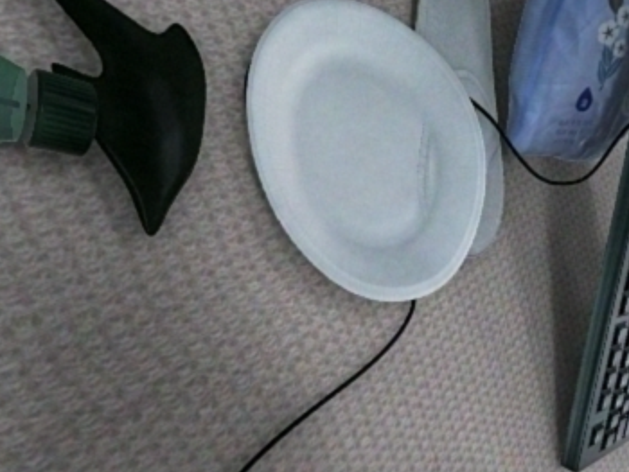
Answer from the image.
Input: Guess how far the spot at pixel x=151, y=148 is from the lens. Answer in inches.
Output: 9.2 in
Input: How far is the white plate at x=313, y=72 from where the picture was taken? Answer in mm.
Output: 313 mm
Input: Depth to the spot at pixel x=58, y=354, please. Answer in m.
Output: 0.213 m
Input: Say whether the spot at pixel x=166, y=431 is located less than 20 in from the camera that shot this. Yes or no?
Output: yes
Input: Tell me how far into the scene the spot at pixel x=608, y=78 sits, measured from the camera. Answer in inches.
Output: 15.1 in
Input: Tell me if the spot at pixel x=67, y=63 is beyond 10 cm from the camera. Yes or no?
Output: yes
